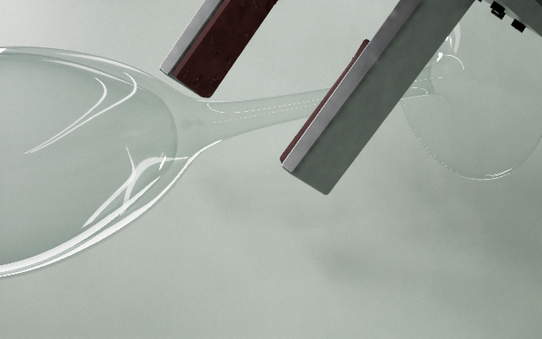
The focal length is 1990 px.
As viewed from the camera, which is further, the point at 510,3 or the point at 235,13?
the point at 235,13

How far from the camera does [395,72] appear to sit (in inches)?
20.75

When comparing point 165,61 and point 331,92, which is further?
point 165,61

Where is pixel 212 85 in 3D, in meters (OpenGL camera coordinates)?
(-0.017, 0.024, -0.569)

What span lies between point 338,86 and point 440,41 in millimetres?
31

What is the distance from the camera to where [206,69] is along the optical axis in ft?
1.854

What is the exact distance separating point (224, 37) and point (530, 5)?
0.305 feet

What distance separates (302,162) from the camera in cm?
52.4

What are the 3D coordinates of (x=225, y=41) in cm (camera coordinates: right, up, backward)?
(-1.3, 3.6, -56.4)

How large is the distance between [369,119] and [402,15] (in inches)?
1.18

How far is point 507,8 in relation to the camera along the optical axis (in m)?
0.513

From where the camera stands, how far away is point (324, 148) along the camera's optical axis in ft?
1.726

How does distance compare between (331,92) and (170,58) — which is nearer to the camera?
(331,92)

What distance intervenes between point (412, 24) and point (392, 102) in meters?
0.024

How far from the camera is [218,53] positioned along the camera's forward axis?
564 mm

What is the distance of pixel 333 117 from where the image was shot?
0.523 meters

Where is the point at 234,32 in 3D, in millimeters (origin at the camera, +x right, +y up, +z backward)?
(-10, 39, -564)

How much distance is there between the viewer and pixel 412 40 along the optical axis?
52.4 cm

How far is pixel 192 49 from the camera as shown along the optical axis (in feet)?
1.835
